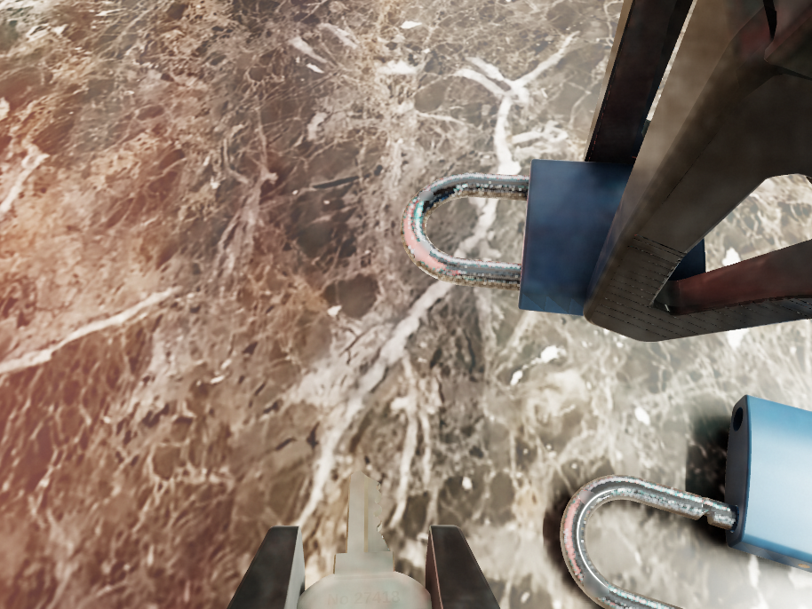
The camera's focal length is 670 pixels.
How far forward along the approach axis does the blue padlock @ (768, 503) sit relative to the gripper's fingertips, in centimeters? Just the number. 4.3
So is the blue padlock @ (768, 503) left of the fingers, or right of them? right
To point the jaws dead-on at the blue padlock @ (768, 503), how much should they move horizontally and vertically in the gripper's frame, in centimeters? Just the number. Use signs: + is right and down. (9.1, 3.6)
